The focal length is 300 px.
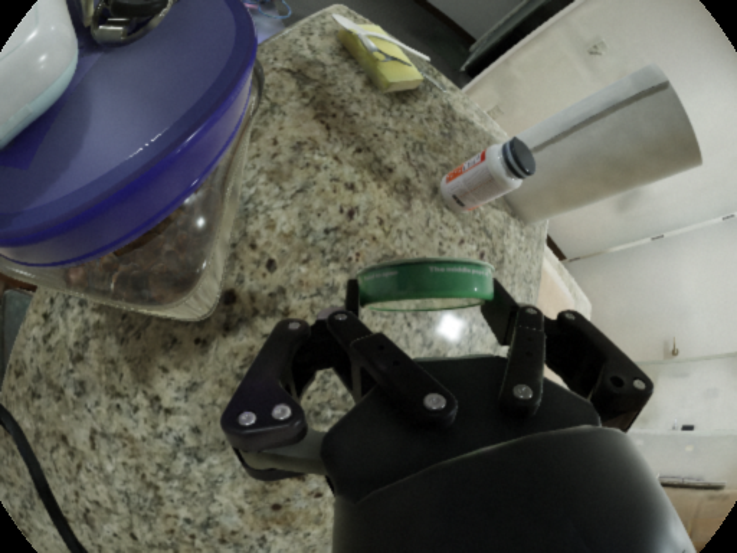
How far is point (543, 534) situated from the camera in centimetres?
2.2

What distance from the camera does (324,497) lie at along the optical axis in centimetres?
20.5

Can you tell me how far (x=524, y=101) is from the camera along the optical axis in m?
1.29

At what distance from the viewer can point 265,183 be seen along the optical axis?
0.767 feet

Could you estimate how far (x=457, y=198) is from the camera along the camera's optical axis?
305mm

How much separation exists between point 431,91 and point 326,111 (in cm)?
18.4

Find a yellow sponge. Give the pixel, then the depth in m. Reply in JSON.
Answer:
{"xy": [395, 78], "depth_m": 0.302}

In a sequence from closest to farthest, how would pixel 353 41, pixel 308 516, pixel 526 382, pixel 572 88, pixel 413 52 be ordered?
pixel 526 382 < pixel 308 516 < pixel 353 41 < pixel 413 52 < pixel 572 88

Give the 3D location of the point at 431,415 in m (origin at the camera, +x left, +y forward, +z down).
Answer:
(-0.015, 0.066, 0.034)

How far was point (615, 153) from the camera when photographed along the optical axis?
0.23 m

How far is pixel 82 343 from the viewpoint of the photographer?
14.4 centimetres

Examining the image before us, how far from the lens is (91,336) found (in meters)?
0.15

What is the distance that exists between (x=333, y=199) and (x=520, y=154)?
180 mm

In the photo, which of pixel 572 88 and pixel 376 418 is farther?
pixel 572 88

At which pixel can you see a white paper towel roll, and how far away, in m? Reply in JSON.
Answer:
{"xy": [593, 146], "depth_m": 0.248}

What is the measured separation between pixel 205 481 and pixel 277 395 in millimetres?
183

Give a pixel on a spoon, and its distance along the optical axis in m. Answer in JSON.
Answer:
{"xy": [343, 22], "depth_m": 0.281}

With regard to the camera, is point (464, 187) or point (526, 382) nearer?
point (526, 382)

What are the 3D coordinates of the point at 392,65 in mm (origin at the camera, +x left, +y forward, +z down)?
(-30, 305, -263)

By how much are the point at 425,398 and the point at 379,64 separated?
1.197ft

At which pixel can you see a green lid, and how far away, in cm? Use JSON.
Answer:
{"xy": [438, 281], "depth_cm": 11.9}
